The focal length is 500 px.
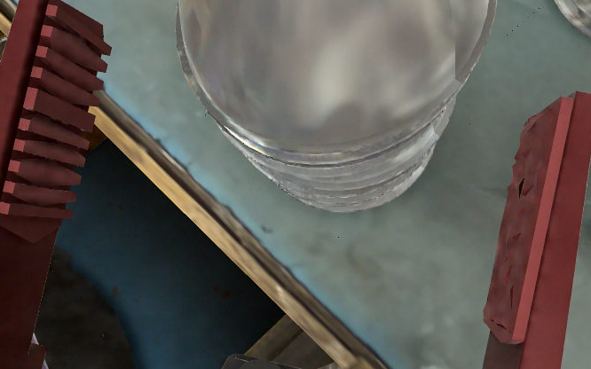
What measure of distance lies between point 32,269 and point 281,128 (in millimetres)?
62

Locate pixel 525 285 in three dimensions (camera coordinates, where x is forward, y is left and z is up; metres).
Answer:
(0.081, -0.039, -0.017)

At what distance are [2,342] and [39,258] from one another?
0.018 m

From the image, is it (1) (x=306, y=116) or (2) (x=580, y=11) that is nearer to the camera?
(1) (x=306, y=116)

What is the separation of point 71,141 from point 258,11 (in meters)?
0.053

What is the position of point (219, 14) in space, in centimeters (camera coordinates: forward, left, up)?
(8.9, 1.3, 2.9)

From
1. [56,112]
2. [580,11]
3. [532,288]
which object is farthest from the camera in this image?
[580,11]

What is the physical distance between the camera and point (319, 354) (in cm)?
87.3

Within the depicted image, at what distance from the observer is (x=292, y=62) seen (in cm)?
8.9

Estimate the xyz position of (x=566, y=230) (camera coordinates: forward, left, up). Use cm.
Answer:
(8.0, -4.6, -0.8)

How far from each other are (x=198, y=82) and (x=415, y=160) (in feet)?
0.226

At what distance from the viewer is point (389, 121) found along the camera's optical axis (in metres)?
0.106

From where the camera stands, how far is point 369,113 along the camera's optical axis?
0.101 metres

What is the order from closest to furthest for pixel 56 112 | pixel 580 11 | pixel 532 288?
pixel 532 288 < pixel 56 112 < pixel 580 11

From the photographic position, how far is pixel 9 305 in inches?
4.14

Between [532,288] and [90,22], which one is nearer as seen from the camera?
[532,288]

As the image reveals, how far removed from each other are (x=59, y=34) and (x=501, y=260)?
97 millimetres

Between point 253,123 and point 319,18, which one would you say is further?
point 253,123

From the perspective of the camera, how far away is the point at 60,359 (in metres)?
0.713

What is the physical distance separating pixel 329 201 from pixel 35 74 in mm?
100

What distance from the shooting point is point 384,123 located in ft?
0.346

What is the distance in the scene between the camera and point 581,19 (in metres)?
0.198

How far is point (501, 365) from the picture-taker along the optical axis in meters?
0.088
